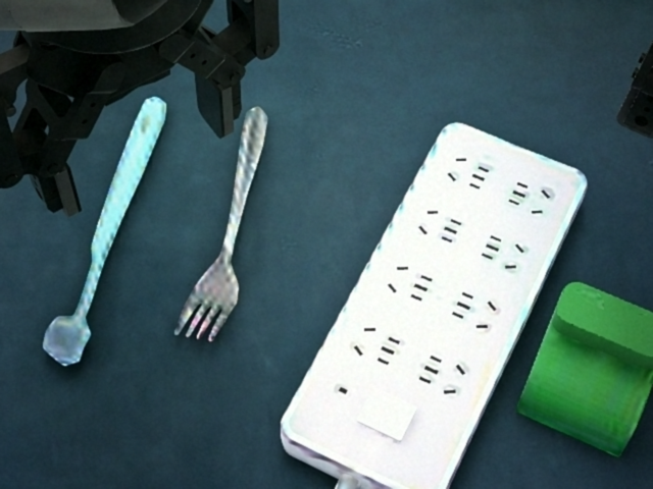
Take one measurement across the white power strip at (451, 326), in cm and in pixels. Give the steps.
Physical size ≈ 9.4 cm
Opposite edges: (357, 283), (511, 354)
Size in pixels = √((511 − 357)² + (354 − 283)²) = 170 px
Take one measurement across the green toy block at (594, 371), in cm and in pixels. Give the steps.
Physical size ≈ 8.0 cm
Opposite edges: (569, 434), (623, 299)
Size in pixels = √((623 − 569)² + (434 − 299)²) = 145 px
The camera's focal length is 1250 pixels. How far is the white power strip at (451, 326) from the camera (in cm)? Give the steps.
Distance from the camera = focal length × physical size ÷ size in pixels = 1250 × 9.4 ÷ 170 = 69.1 cm
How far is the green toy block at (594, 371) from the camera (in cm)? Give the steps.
Distance from the camera = focal length × physical size ÷ size in pixels = 1250 × 8.0 ÷ 145 = 69.0 cm
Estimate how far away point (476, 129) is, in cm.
76.5
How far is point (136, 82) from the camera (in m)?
0.515
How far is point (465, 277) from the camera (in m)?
0.708
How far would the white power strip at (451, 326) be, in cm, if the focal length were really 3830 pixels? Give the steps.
Distance from the camera = focal length × physical size ÷ size in pixels = 3830 × 9.4 ÷ 170 = 211.8 cm
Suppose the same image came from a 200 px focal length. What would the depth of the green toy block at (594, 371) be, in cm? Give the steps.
Distance from the camera = focal length × physical size ÷ size in pixels = 200 × 8.0 ÷ 145 = 11.0 cm
